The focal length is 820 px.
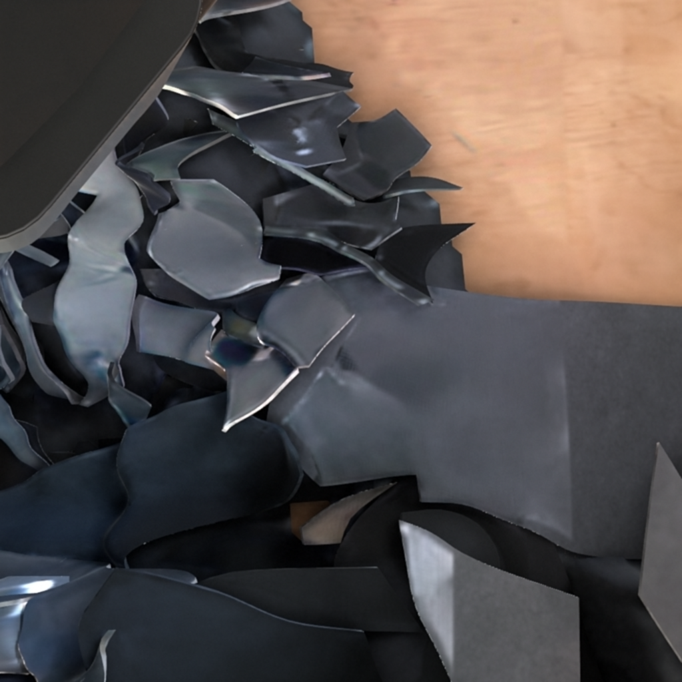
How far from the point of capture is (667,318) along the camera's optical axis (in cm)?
27.6

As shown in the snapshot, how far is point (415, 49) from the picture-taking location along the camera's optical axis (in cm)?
28.8

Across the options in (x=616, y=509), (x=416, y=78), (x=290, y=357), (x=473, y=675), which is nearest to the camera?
(x=473, y=675)

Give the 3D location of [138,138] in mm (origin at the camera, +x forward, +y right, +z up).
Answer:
(230, -57, 57)

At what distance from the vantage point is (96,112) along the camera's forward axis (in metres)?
0.102

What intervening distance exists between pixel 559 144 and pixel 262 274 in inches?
4.63

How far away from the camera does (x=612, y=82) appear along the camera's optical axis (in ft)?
0.952

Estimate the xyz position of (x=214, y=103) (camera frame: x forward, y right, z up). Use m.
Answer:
(0.232, -0.036, 0.067)

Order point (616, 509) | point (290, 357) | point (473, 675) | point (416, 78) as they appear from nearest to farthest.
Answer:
1. point (473, 675)
2. point (290, 357)
3. point (616, 509)
4. point (416, 78)

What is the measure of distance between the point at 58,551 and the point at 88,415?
1.67 inches

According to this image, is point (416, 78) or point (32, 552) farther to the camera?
point (416, 78)

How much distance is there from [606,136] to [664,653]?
0.555ft

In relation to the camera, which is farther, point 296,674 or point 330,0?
point 330,0

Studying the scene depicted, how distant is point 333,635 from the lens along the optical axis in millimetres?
224

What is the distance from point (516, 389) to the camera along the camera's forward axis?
0.265 m

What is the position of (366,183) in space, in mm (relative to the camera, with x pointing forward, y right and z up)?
(262, 8, 50)

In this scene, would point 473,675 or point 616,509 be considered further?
point 616,509

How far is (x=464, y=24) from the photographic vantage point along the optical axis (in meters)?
0.291

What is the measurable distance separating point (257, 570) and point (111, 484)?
0.054 metres

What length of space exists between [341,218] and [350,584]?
0.111 m

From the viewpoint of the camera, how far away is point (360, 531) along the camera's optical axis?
9.89 inches

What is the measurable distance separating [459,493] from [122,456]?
0.104m

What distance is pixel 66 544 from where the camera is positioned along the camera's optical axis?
0.230 metres
